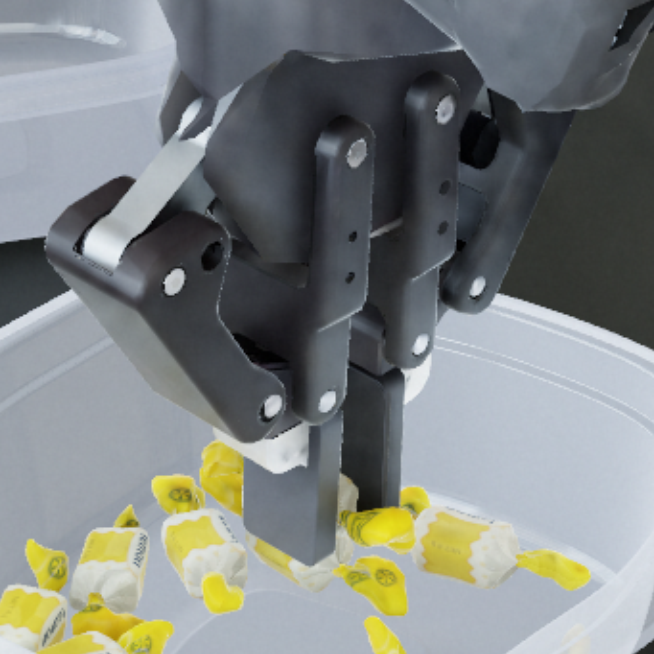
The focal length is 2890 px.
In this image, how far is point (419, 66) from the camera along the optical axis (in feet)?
1.840

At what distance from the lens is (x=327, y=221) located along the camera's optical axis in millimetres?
550

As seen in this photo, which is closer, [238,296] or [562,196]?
[238,296]

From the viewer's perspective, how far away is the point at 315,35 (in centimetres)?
51.7

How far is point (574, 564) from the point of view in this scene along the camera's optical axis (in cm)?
64.0

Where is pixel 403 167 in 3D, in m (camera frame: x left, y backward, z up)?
(-0.015, -0.568, 0.031)

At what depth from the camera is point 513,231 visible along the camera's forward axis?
0.605 meters

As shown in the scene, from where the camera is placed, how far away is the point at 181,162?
53.4 cm

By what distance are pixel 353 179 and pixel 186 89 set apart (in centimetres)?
3.7

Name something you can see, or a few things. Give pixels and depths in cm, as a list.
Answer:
- sweet [390, 532]: 59.6 cm

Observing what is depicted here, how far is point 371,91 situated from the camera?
0.552 meters

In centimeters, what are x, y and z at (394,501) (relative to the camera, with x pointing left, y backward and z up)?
(-1.4, -61.7, -3.7)

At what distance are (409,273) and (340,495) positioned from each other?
0.192 feet

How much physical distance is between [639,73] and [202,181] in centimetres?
36.8

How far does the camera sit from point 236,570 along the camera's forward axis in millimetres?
641

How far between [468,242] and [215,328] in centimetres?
8.1

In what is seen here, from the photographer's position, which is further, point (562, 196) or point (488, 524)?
point (562, 196)
